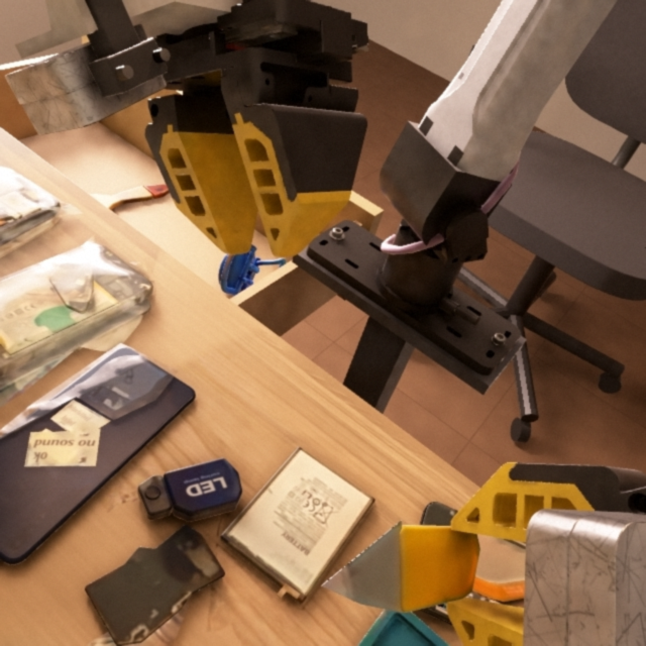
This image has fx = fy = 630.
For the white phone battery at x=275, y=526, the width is 61 mm.
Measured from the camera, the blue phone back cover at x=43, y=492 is 359 mm away.
